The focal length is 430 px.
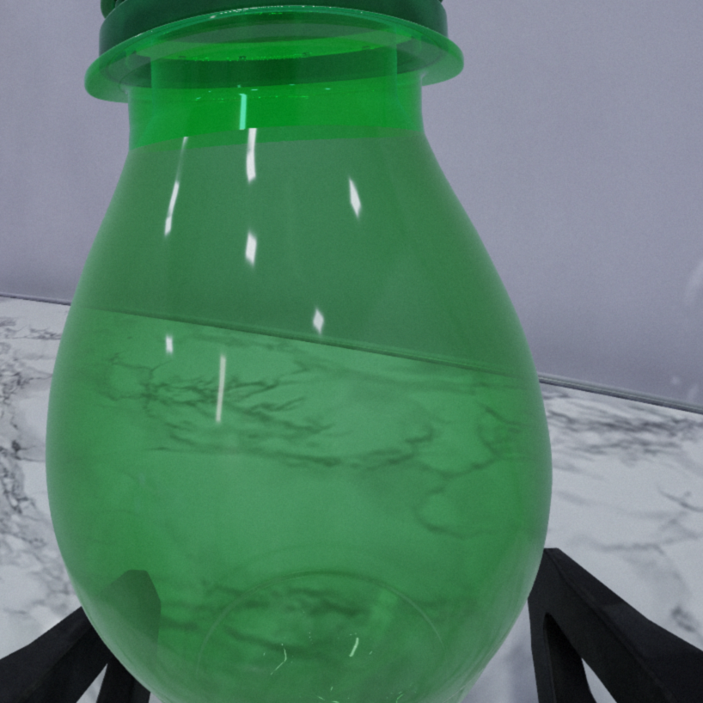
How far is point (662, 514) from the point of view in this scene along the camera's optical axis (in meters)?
0.157

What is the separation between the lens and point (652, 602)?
0.117 meters

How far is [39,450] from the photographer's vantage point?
0.197m

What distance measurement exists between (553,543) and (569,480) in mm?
43

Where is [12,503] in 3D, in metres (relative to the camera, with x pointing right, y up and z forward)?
(-0.168, -0.073, 0.158)

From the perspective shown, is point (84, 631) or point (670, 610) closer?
point (84, 631)

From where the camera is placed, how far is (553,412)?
0.777 ft

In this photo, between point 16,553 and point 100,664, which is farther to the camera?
point 16,553

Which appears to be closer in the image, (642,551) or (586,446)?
(642,551)

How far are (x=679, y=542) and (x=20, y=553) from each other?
289 millimetres

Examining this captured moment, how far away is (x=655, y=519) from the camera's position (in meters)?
0.155

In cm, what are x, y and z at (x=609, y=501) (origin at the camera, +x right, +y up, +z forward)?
(12.1, -6.8, 16.9)

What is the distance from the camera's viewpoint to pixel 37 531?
146 millimetres

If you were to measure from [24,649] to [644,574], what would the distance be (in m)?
0.196

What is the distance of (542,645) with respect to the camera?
0.241 feet

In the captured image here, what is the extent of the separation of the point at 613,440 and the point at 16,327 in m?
0.545

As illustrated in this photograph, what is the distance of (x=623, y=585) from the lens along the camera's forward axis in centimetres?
12.7
